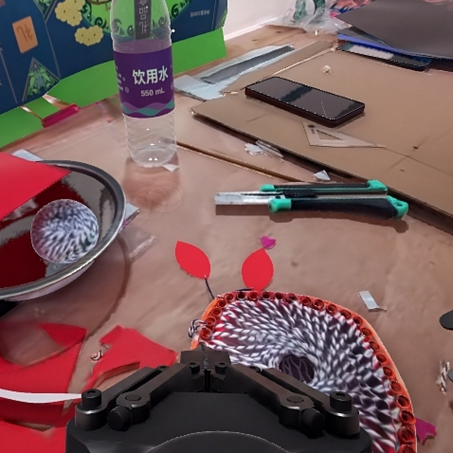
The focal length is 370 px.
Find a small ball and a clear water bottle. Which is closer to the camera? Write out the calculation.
Small ball: at (73, 230), depth ≈ 28.3 cm
Clear water bottle: at (143, 18), depth ≈ 34.6 cm
Compare the depths: 28.3 < 34.6
Closer: small ball
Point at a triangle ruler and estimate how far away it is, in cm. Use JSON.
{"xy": [316, 140], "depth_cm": 44.9}
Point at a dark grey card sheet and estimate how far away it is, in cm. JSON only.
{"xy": [413, 22], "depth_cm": 78.9}
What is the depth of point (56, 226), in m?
0.281
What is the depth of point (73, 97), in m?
0.587
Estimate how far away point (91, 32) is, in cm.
59.5
